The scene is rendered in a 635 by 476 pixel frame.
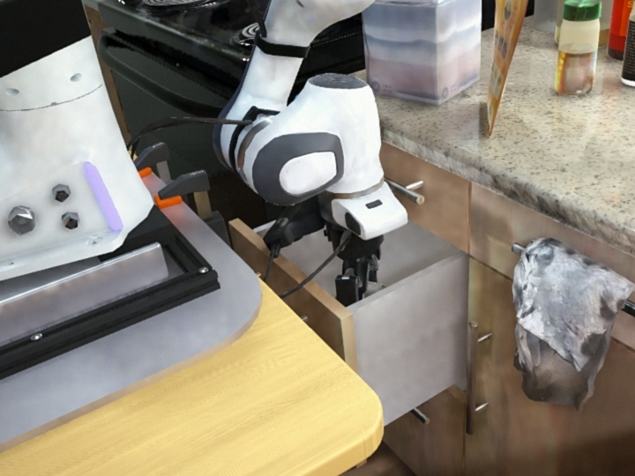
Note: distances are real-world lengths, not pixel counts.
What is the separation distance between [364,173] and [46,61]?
369mm

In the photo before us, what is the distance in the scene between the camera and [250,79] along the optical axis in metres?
0.785

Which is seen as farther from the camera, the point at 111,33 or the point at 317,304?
the point at 111,33

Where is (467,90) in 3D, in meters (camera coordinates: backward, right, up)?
(-0.888, 0.209, 0.206)

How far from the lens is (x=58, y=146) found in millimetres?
598

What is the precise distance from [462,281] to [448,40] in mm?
326

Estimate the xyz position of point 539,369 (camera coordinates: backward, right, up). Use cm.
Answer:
(-75.8, 26.5, -15.7)

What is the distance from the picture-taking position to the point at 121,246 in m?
0.641

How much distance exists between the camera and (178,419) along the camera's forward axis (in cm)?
51.6

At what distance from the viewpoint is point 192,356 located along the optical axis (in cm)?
56.7

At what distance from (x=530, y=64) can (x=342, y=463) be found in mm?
701

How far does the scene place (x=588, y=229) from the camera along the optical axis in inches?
23.68

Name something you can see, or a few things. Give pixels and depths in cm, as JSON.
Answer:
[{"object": "grey towel", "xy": [549, 277], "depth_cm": 64.6}, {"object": "tissue box", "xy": [402, 33], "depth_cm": 83.4}, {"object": "small jar", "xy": [580, 40], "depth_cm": 78.5}, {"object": "yellow food packet", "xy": [510, 2], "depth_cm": 71.3}]

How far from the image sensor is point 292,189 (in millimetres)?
719

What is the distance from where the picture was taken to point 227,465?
47.2 cm

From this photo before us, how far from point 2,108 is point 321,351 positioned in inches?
14.35

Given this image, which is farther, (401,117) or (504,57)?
(401,117)
